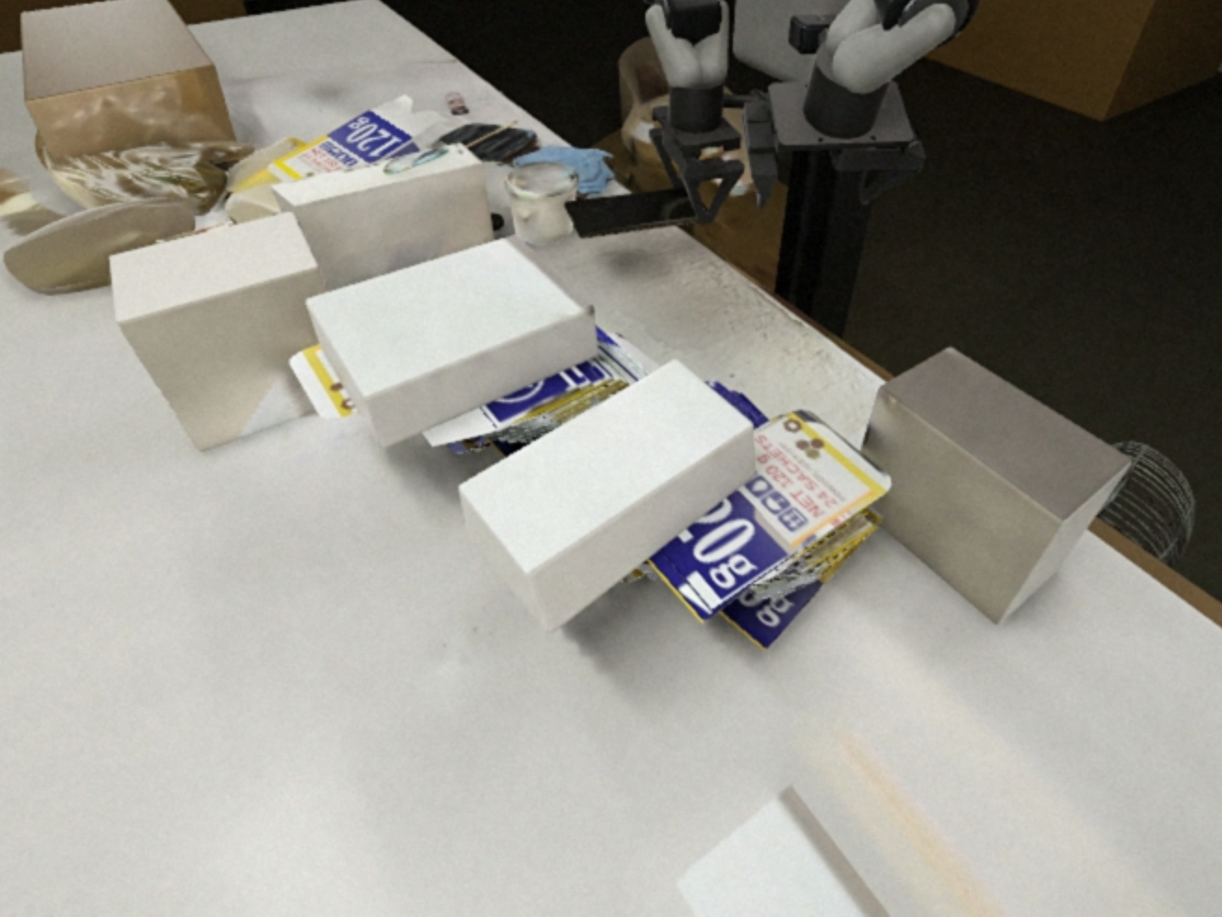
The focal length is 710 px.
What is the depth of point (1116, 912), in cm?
40.1
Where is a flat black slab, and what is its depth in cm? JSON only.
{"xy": [642, 214], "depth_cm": 79.3}
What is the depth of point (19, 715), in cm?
47.4
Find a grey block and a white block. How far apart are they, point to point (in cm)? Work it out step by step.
Grey block: at (1009, 452), depth ≈ 48.0 cm
White block: at (672, 423), depth ≈ 46.8 cm
Gap in the image plane ≈ 22.8 cm
Depth gap = 48.0 - 46.8 = 1.2 cm
Straight-line distance = √(gap in the image plane² + depth gap²) = √(22.8² + 1.2²) = 22.8 cm
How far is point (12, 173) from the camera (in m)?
1.034
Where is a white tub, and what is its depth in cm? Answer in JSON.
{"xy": [551, 214], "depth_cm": 87.3}
